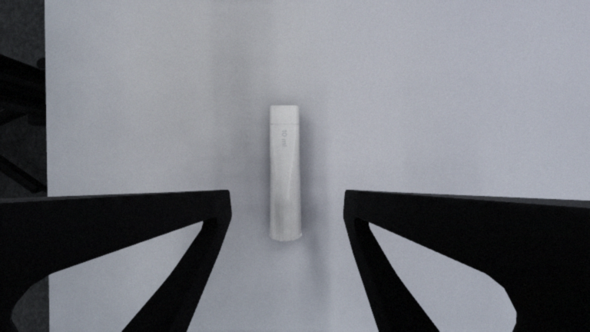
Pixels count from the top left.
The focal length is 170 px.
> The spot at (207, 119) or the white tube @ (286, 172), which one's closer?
white tube @ (286, 172)
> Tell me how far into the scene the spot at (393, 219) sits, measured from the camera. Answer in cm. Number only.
4.2
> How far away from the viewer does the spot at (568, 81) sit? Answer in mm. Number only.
131
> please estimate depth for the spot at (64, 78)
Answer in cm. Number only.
13.1
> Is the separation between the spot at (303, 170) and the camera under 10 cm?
No
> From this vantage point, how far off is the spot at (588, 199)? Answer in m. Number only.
0.131
